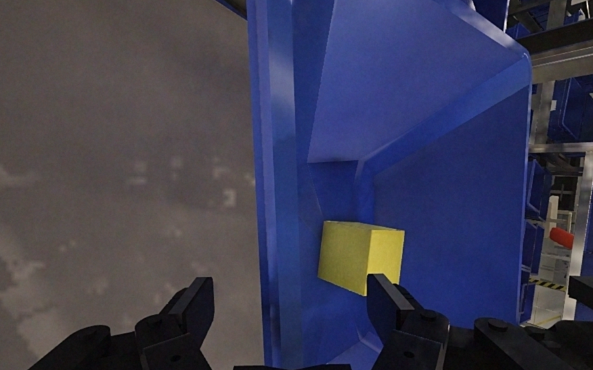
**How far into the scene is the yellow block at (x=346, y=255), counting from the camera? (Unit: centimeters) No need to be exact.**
That's 28 cm.

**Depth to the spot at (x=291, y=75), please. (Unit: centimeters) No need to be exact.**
11 cm or so.

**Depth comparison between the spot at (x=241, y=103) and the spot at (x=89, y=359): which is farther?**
Farther: the spot at (x=241, y=103)

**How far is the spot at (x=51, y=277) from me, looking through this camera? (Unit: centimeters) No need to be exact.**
Roughly 26 cm from the viewpoint.

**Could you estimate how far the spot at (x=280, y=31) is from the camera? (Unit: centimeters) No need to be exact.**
The spot at (x=280, y=31) sits about 10 cm away.

